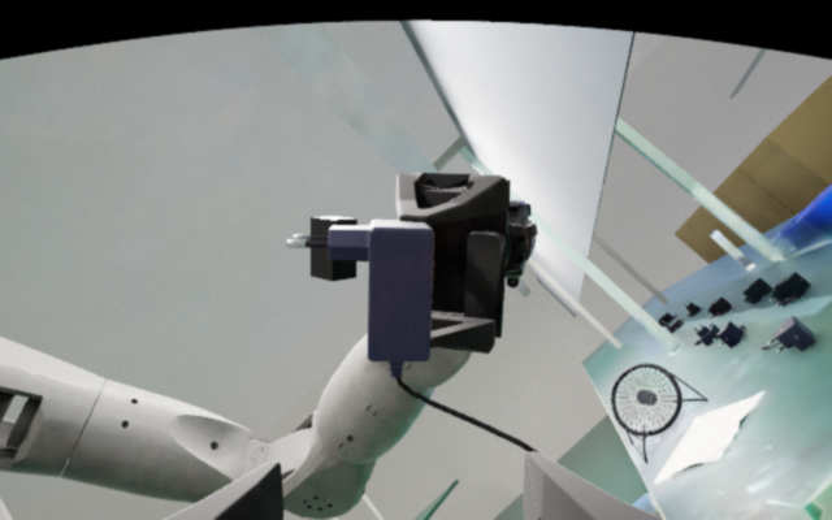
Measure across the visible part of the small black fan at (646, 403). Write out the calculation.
Physical size ≈ 14.0 cm
Edge pixels: (619, 377), (670, 425)
Size in pixels = √((670 - 619)² + (425 - 377)²) = 70 px
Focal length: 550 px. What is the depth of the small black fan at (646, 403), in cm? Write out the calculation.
Depth = focal length · physical size / size in pixels = 550 · 14.0 / 70 = 110.0 cm
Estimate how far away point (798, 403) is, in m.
0.76
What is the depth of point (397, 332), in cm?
24.2
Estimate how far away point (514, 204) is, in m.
0.45
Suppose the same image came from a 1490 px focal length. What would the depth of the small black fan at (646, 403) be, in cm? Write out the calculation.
Depth = focal length · physical size / size in pixels = 1490 · 14.0 / 70 = 298.0 cm
